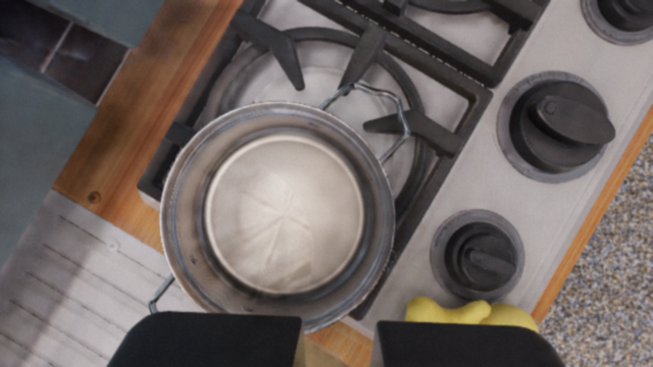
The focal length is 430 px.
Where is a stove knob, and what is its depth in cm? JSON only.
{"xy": [555, 128], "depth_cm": 20.5}
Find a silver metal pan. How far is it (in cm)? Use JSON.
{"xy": [310, 207], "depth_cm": 20.8}
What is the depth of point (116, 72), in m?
0.243
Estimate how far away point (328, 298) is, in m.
0.200
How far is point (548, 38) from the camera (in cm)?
22.8
